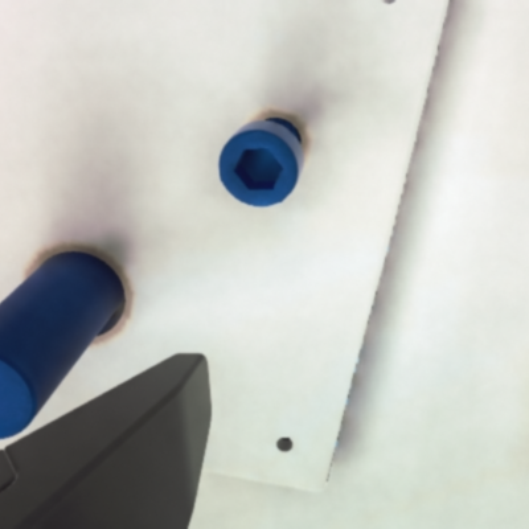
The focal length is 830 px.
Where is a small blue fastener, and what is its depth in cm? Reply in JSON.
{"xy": [263, 179], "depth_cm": 13.6}
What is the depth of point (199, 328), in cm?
16.1
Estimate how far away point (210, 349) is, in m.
0.16
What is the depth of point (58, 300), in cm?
13.9
